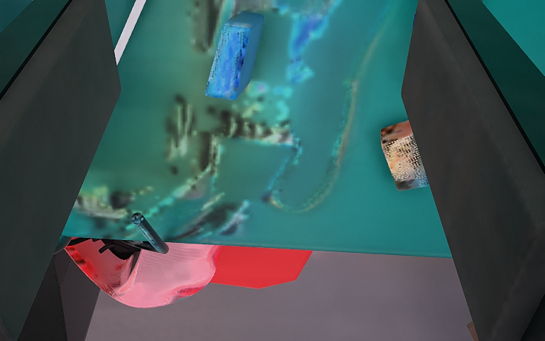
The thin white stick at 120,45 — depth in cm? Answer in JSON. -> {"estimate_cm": 23.9}
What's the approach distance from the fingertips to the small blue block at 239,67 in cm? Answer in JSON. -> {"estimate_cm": 12.5}
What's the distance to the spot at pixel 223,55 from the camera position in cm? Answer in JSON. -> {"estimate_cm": 22.6}
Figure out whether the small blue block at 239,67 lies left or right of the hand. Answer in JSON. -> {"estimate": "left"}
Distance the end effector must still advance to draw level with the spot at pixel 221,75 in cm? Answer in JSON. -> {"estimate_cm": 12.4}
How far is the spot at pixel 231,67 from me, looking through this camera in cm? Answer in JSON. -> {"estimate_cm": 22.9}
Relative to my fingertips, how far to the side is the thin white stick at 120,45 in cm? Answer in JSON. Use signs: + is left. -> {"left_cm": 6.5}
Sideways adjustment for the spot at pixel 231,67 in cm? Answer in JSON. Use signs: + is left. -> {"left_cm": 1.6}
